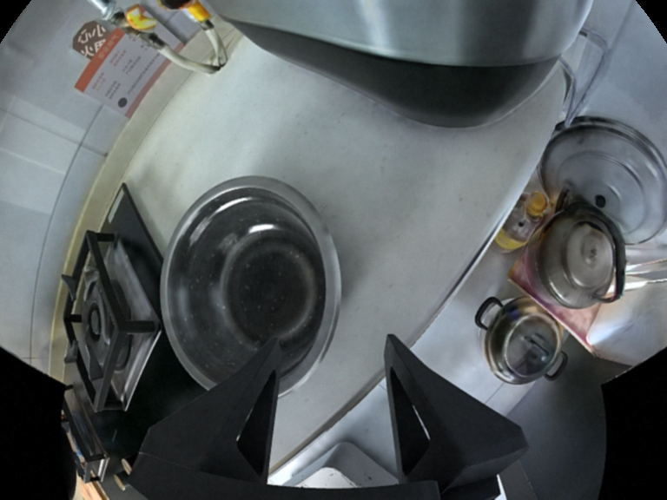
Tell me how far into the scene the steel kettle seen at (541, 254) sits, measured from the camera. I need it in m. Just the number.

0.450

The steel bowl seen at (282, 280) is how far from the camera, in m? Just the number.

0.239

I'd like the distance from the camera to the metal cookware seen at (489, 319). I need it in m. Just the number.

0.756

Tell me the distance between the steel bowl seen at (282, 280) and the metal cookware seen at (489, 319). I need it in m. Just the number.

0.779

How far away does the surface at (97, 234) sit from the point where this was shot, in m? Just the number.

0.312

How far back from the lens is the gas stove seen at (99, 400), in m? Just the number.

0.240

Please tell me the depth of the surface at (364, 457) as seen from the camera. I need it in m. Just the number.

0.800

